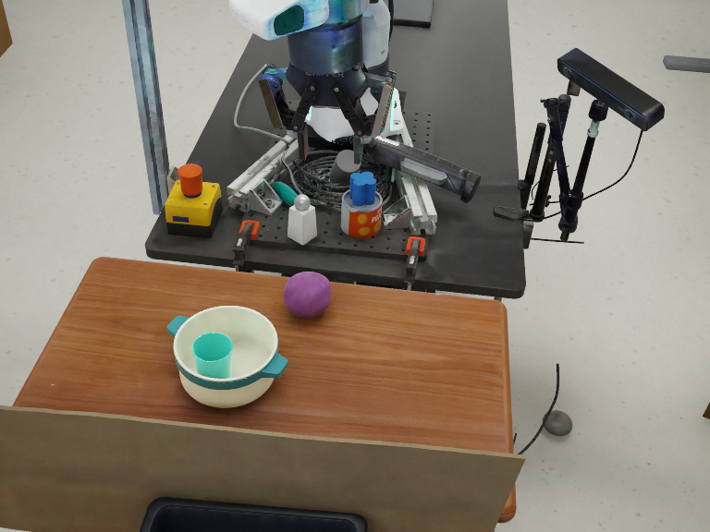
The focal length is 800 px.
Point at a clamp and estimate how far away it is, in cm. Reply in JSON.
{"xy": [247, 227], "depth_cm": 125.0}
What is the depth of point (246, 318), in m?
1.02
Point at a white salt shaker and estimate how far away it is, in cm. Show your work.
Location: (305, 230)
Edges: (302, 193), (302, 244)
Span in the image = 244 - 193 = 51 px
Actual span: about 8.3 cm
Depth = focal length * actual span / span in the image = 800 * 8.3 / 51 = 130.2 cm
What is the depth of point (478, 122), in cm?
159.8
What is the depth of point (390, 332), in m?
1.08
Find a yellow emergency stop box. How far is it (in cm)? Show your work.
Location: (199, 219)
Edges: (169, 194), (220, 213)
Span in the image = sqrt((220 - 169)^2 + (213 - 194)^2) = 54 px
Actual span: about 9.3 cm
Depth = focal length * actual span / span in the image = 800 * 9.3 / 54 = 137.8 cm
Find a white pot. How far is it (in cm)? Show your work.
Location: (258, 360)
Edges: (178, 369), (278, 342)
Span in the image = sqrt((278 - 178)^2 + (369 - 342)^2) = 104 px
Actual span: about 12.2 cm
Depth = focal length * actual span / span in the image = 800 * 12.2 / 104 = 93.8 cm
